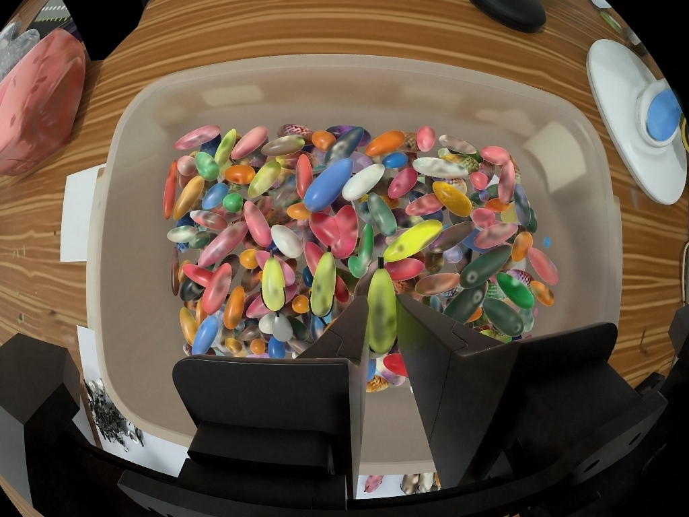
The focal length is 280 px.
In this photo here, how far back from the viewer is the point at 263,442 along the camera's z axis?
0.038 m

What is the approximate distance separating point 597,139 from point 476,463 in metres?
0.191

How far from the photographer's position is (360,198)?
0.196 m

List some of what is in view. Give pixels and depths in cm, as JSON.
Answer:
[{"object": "white desk fan", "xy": [635, 134], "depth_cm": 18.3}, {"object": "pink pouch", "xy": [46, 135], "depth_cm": 18.0}]

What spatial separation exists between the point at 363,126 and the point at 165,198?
5.56 inches

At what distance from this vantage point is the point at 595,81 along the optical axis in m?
0.196

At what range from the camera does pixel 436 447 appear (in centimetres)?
6.5

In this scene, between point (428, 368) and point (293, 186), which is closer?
point (428, 368)

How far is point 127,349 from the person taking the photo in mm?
135

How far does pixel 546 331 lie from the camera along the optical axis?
0.162 metres

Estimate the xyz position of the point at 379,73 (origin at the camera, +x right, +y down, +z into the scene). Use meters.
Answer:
(0.018, -0.096, 0.124)

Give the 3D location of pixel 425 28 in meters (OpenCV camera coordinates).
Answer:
(0.081, -0.229, 0.211)

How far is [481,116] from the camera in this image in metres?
0.149

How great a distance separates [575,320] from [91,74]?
581mm

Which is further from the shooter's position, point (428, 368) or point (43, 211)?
point (43, 211)

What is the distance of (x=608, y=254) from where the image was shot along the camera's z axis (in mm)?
116

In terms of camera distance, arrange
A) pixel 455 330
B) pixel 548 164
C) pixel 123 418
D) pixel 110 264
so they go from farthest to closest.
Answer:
pixel 123 418, pixel 548 164, pixel 110 264, pixel 455 330

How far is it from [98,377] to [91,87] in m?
0.358
